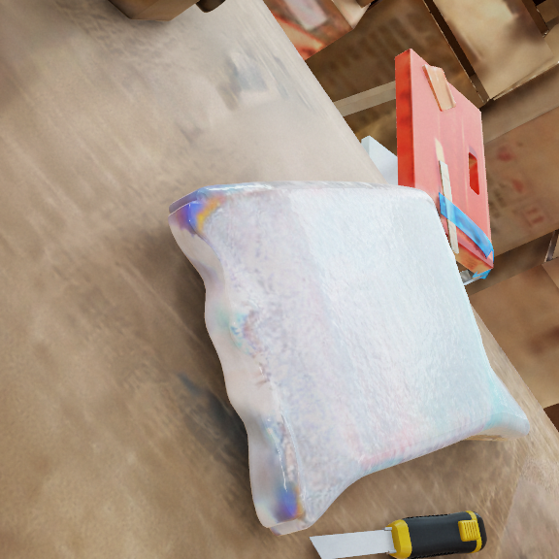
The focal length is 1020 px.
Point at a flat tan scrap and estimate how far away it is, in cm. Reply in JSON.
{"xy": [441, 97], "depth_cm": 182.8}
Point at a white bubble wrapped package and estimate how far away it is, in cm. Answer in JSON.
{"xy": [322, 395], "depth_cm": 74.0}
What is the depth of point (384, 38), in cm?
228.9
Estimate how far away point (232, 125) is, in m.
0.89
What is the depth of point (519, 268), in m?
2.28
